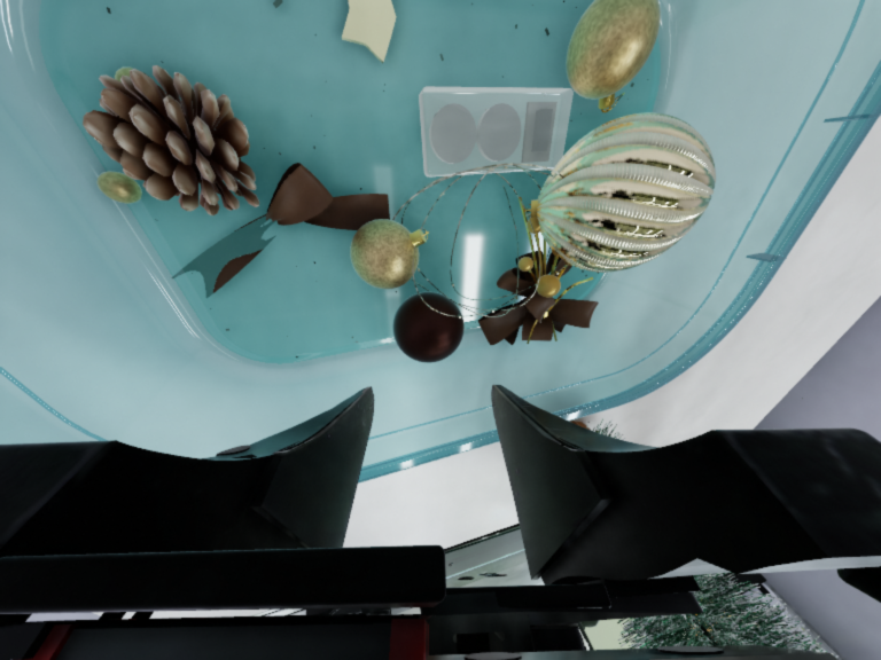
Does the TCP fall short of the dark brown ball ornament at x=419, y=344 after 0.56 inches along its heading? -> yes
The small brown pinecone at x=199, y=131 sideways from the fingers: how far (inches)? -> 3.1 inches to the left
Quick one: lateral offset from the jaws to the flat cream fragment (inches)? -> 1.0 inches to the left
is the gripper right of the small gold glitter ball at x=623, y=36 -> no
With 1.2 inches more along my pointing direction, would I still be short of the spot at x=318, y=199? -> yes
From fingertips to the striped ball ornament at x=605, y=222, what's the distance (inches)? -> 4.7 inches
